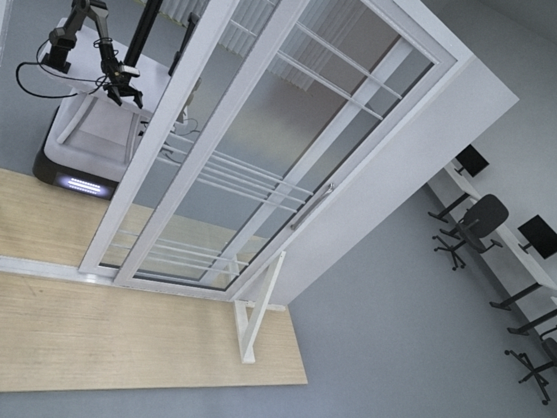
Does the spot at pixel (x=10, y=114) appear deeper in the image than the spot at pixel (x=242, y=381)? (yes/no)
Yes.
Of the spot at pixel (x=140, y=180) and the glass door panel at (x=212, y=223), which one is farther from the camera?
The glass door panel at (x=212, y=223).
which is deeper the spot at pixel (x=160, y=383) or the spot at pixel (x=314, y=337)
The spot at pixel (x=314, y=337).
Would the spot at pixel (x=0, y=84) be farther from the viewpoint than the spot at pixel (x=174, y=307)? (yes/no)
Yes.
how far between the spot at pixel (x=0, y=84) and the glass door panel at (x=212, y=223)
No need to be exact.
7 feet.
